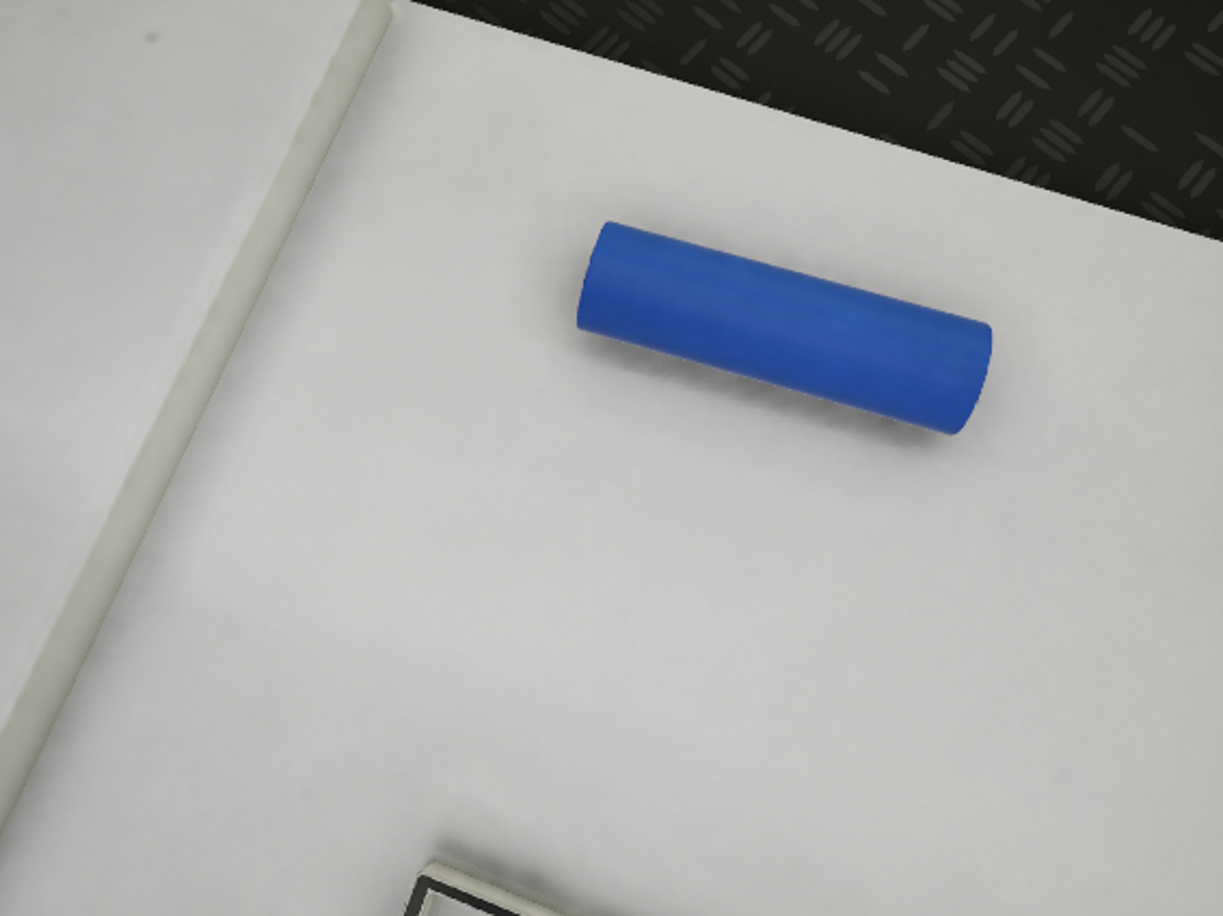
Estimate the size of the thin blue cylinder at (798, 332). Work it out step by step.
True size ≈ 4.9 cm
Edges: (585, 274), (982, 383)
Apparent size = √((982 - 585)² + (383 - 274)²) = 412 px
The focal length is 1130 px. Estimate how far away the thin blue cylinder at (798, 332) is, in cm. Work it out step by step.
Depth = focal length × true size / apparent size = 1130 × 4.9 / 412 = 13.4 cm
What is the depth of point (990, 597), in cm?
14.0
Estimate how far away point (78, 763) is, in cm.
13.8
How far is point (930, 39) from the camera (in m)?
0.172
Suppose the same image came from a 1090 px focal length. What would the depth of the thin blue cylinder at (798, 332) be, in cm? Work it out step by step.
Depth = focal length × true size / apparent size = 1090 × 4.9 / 412 = 13.0 cm
